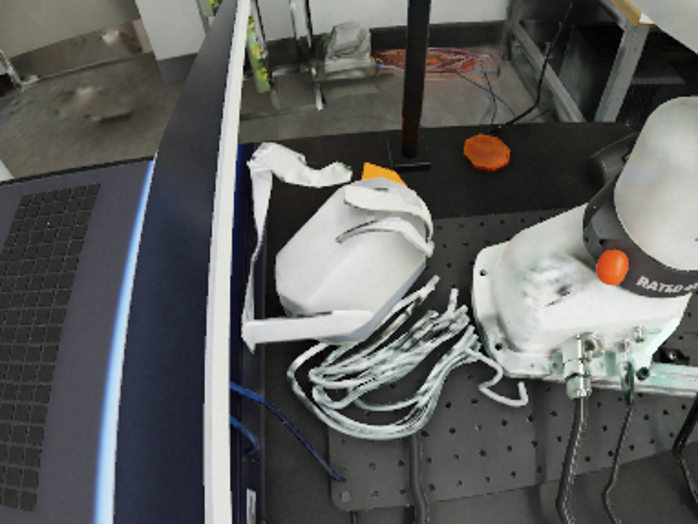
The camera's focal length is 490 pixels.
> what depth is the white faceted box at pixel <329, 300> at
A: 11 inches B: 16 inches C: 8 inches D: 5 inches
B: 16 inches
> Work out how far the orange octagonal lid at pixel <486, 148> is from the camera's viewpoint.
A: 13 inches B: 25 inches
B: 25 inches
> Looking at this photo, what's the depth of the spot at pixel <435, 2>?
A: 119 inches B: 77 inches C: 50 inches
B: 77 inches
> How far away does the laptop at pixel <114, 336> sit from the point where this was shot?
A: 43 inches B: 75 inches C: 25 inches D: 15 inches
D: 15 inches
